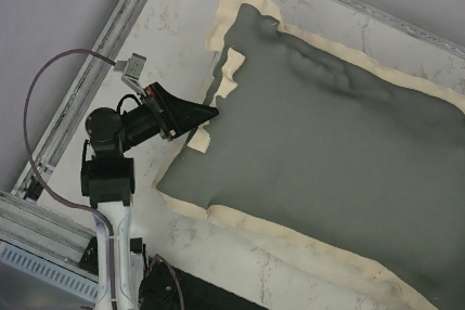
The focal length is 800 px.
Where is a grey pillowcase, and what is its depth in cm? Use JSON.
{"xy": [351, 189], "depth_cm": 141.2}
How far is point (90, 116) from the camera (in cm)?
126.1
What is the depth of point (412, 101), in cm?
152.8
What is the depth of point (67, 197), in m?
1.69
